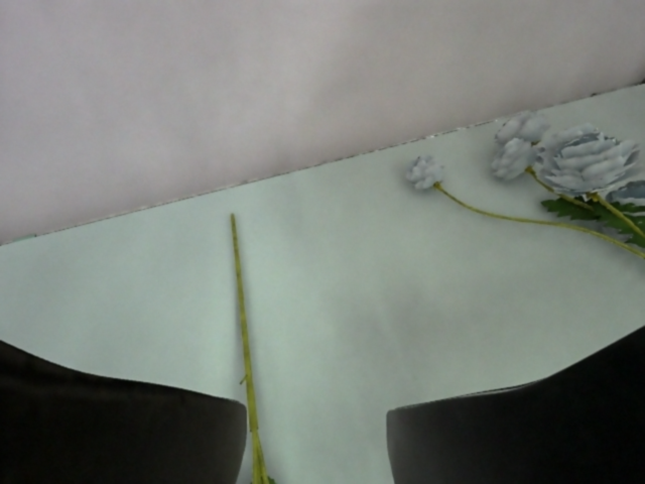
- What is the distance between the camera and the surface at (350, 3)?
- About 290 mm
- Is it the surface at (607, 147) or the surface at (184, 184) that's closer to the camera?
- The surface at (607, 147)
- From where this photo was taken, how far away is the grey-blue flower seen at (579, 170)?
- About 249 mm
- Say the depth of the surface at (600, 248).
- About 281 mm
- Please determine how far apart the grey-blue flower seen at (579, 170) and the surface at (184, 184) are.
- About 490 mm
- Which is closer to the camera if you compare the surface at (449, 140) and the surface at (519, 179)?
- The surface at (519, 179)
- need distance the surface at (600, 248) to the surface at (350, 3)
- About 389 mm
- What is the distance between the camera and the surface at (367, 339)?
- About 244 mm
